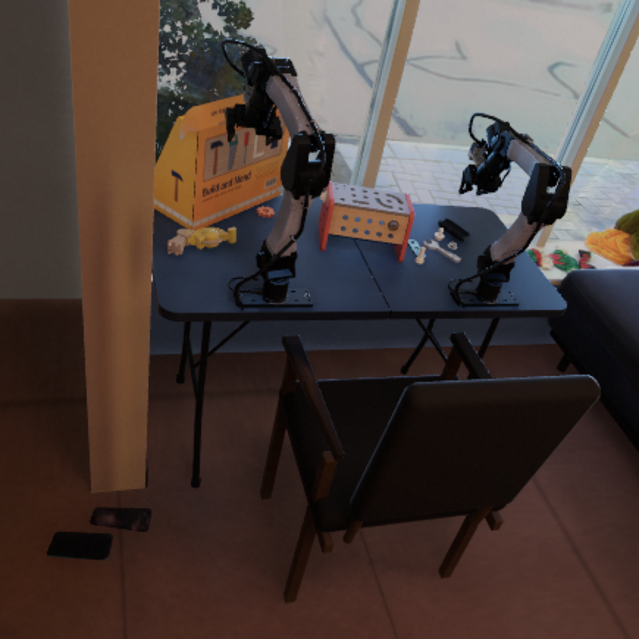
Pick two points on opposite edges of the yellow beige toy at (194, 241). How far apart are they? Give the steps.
Actual size ≈ 19.0 cm
Edge pixels: (167, 243), (236, 238)
Apparent size = sqrt((236 - 167)^2 + (243 - 238)^2) = 69 px
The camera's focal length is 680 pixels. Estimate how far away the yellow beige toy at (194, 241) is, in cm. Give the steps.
Depth = focal length * actual size / apparent size = 680 * 19.0 / 69 = 187.2 cm
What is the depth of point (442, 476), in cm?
145.1
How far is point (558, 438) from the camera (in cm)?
144.7
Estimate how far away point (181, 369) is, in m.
2.418
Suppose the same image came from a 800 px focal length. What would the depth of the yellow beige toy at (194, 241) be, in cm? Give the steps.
Depth = focal length * actual size / apparent size = 800 * 19.0 / 69 = 220.3 cm
